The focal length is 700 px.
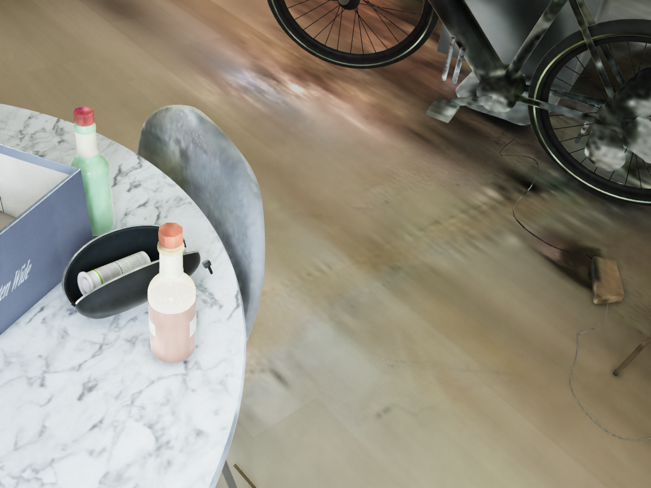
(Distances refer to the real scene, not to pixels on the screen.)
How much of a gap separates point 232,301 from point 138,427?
0.20 metres

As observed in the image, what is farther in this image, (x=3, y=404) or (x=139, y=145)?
(x=139, y=145)

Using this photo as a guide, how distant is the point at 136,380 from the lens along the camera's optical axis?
0.75 metres

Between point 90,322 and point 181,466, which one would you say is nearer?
point 181,466

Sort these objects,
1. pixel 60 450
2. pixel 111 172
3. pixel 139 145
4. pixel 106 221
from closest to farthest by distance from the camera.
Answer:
pixel 60 450 < pixel 106 221 < pixel 111 172 < pixel 139 145

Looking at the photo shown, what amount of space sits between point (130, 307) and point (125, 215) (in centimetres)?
20.1

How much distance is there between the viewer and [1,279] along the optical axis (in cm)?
74.3

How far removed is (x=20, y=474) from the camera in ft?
2.15

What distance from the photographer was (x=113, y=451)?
68.6cm

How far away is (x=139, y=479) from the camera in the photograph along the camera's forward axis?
667mm

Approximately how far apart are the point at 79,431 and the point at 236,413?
0.16 m

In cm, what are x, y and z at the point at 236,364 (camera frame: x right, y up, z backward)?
(-10.1, -13.5, -78.7)

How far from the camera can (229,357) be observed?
0.79m

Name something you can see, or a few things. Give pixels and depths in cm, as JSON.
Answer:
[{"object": "pink bottle", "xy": [176, 338], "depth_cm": 74.8}]

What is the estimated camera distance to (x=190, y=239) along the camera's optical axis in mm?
940

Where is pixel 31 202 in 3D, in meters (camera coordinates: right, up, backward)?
(-0.377, 0.053, -0.895)

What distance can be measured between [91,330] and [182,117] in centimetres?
42.2

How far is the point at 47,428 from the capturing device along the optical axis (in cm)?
69.6
